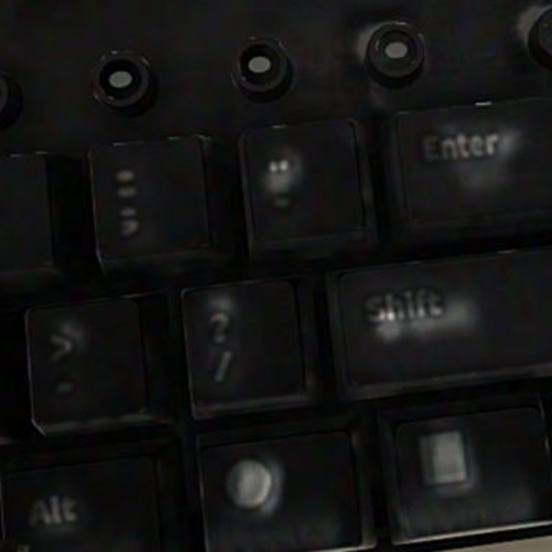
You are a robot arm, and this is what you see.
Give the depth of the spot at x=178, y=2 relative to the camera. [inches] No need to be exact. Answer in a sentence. I'd say 5 in.
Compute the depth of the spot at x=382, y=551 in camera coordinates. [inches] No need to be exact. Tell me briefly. Estimated at 5 in.
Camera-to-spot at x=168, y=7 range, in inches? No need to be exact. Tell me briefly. About 5 in.
